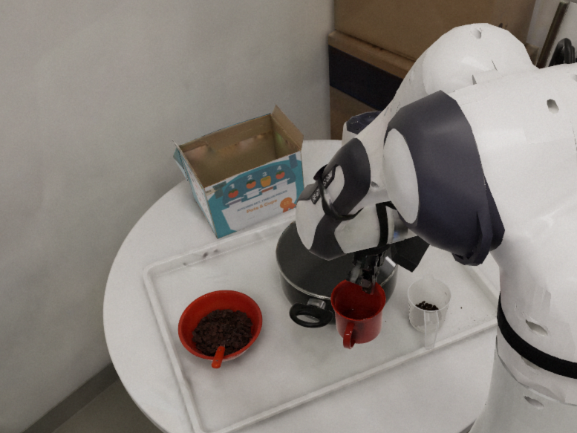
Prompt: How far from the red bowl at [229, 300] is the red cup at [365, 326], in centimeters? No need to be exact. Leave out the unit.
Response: 35

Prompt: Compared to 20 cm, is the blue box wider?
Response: yes

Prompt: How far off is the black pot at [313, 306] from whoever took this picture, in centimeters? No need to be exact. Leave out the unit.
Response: 121

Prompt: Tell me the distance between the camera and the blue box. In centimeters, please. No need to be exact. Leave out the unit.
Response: 140

